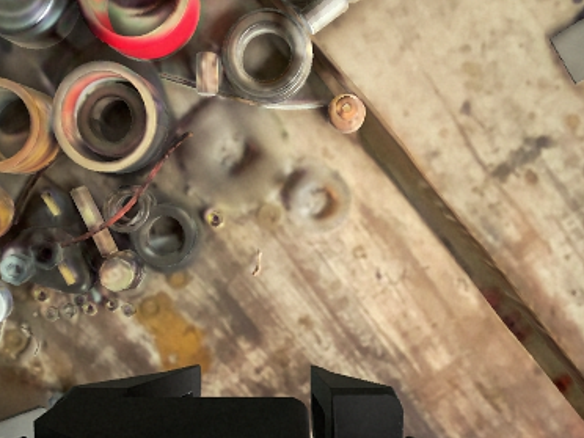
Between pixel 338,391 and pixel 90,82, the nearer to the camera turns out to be pixel 338,391.
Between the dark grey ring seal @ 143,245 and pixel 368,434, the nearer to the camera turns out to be pixel 368,434.
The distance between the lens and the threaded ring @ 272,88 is 18.5 centimeters.
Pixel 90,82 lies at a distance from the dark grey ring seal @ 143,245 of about 8.2 centimeters.
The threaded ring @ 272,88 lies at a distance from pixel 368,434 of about 14.5 centimeters.
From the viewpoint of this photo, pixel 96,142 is 19.3 centimeters away.
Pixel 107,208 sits 19.6 centimeters from the camera.
